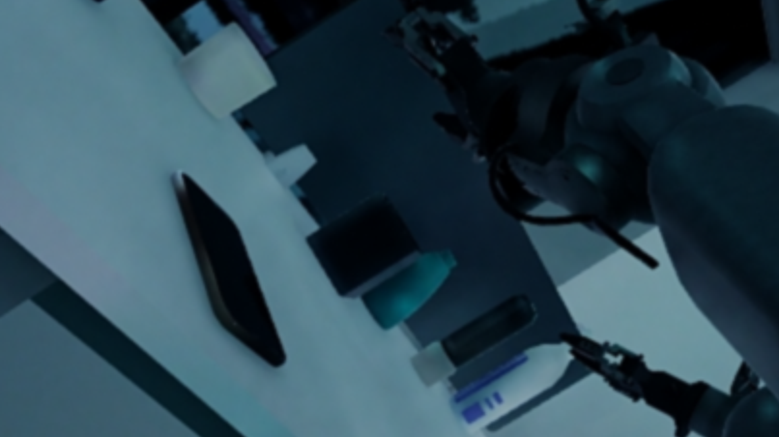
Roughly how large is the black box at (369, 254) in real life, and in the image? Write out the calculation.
True size ≈ 10.4 cm
Opposite edges: (343, 212), (385, 280)
Size in the image = sqrt((385 - 343)^2 + (280 - 212)^2) = 80 px
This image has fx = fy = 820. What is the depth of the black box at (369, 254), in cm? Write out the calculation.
Distance from the camera = focal length * true size / size in the image = 820 * 10.4 / 80 = 106.6 cm
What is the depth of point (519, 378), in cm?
132.3
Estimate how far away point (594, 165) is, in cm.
45.1
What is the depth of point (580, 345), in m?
1.081
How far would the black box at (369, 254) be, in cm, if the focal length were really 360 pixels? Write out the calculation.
Distance from the camera = focal length * true size / size in the image = 360 * 10.4 / 80 = 46.8 cm
